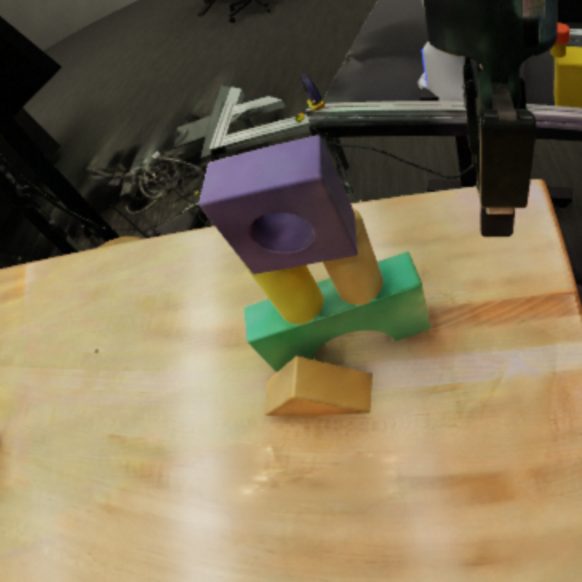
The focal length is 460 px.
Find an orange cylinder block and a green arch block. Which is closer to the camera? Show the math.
Orange cylinder block: pixel (355, 280), depth ≈ 33.4 cm
Green arch block: pixel (290, 341), depth ≈ 37.9 cm
Comparison: 33.4 < 37.9
Closer: orange cylinder block
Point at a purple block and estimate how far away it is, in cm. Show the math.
Pixel: (299, 211)
Endpoints: (214, 224), (345, 193)
Size in pixels = sqrt((345 - 214)^2 + (224 - 193)^2) = 135 px
Physical size ≈ 8.1 cm
Distance from the camera = focal length * physical size / size in pixels = 460 * 8.1 / 135 = 27.6 cm
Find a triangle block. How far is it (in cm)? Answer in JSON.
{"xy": [309, 398], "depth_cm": 35.9}
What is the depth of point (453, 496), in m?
0.319
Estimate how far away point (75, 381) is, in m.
0.490
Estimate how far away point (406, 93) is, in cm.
82.9
